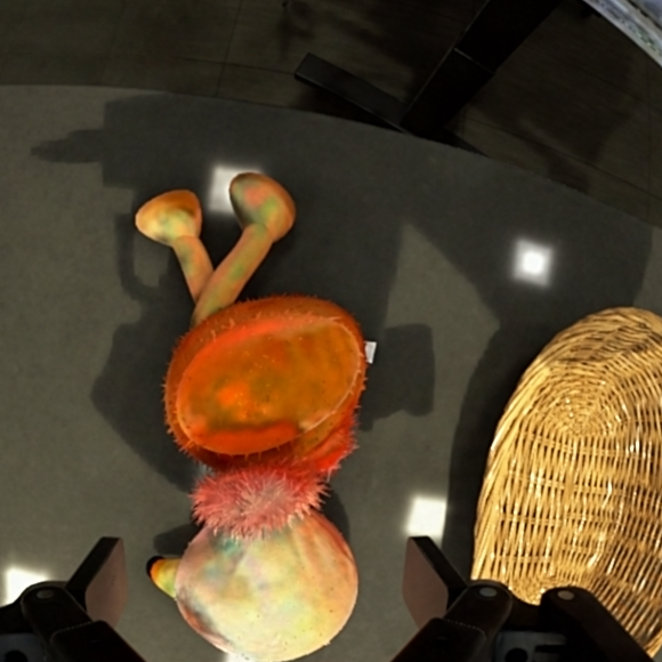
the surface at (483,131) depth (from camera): 1234 mm
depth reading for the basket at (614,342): 249 mm
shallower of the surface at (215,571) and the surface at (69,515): The surface at (215,571)
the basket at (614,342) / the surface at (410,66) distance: 1182 mm
